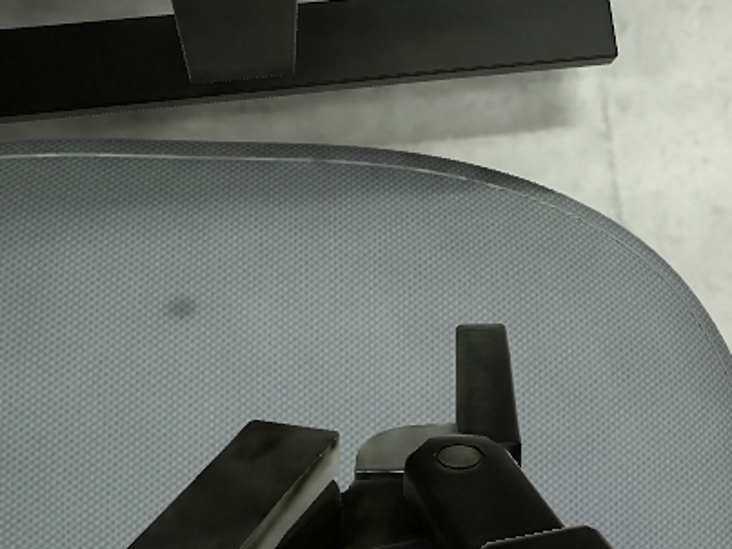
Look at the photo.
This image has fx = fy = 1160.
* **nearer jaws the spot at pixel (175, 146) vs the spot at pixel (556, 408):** The spot at pixel (556, 408).
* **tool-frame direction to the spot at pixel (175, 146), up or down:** Down.
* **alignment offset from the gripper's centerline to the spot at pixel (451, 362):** Left by 1.1 inches, down by 4.6 inches.
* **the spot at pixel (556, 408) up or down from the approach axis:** Down.
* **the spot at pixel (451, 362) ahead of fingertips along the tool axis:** 9.9 inches.
